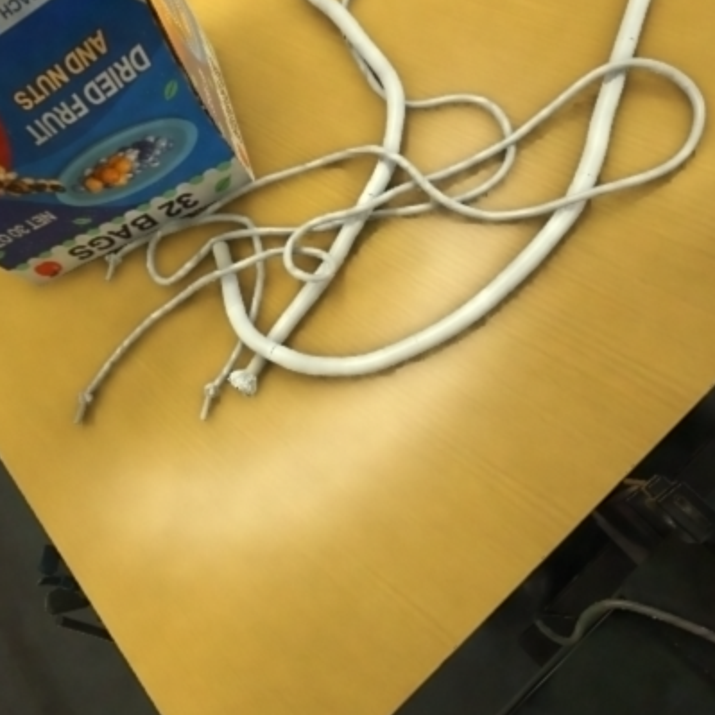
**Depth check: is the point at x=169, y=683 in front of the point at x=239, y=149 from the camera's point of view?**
Yes.

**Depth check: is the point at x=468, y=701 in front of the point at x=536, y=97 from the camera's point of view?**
No.

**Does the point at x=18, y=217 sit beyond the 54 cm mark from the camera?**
No.

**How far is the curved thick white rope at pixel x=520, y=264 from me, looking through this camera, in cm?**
39.7 cm.

